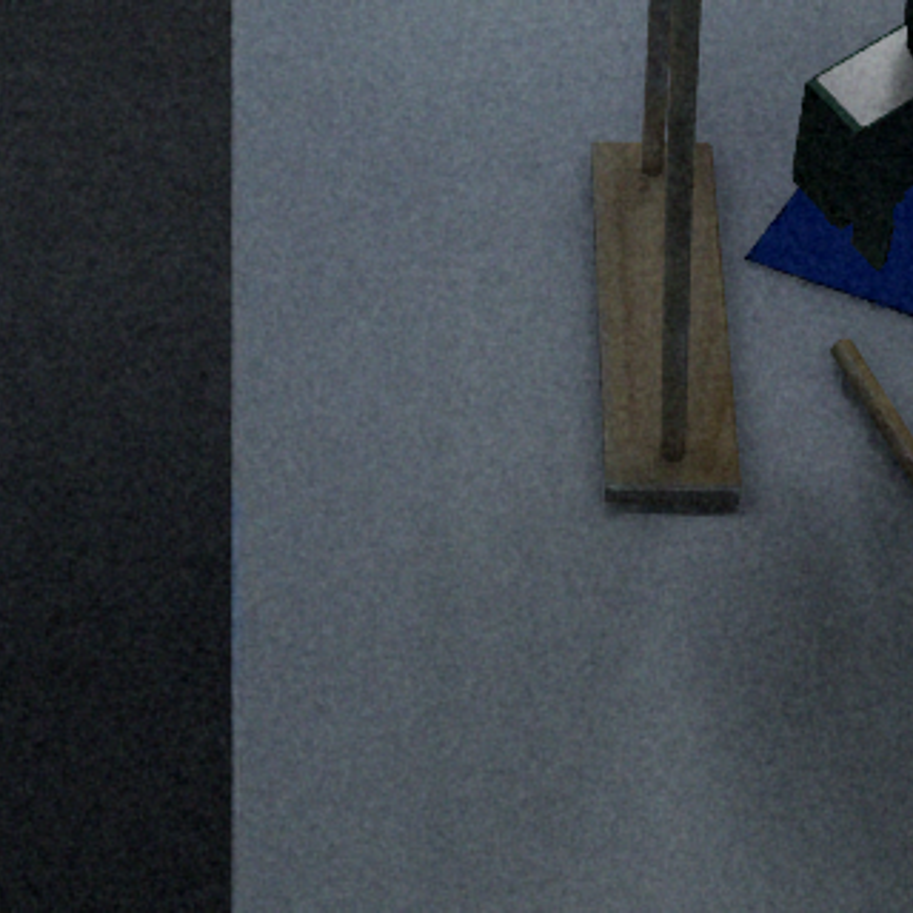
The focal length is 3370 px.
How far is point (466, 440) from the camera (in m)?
2.03
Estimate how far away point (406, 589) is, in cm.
193.3
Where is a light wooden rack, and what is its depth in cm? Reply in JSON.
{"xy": [671, 346], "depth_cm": 194.6}
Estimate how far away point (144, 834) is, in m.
2.77
